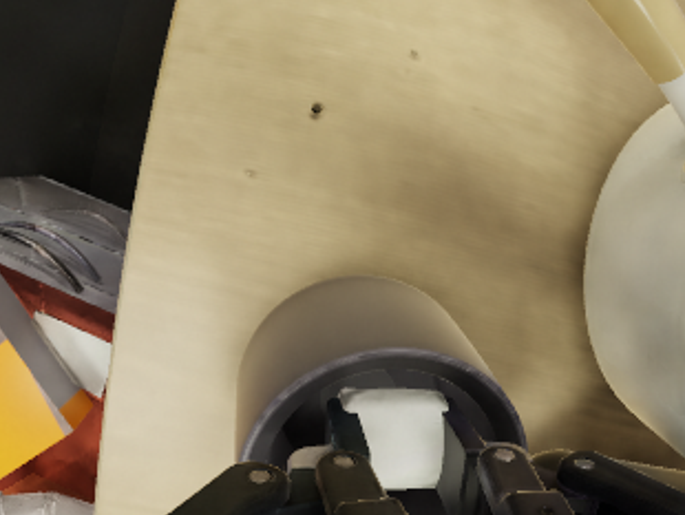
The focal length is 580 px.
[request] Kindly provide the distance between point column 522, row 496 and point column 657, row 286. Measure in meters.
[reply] 0.108 m
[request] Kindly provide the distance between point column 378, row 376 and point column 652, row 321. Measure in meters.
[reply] 0.105 m
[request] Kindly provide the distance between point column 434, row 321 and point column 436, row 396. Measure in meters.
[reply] 0.029 m
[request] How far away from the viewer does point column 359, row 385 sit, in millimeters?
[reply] 223 mm
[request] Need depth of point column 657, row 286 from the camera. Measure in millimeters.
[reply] 174 mm
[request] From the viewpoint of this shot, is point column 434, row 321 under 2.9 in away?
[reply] no
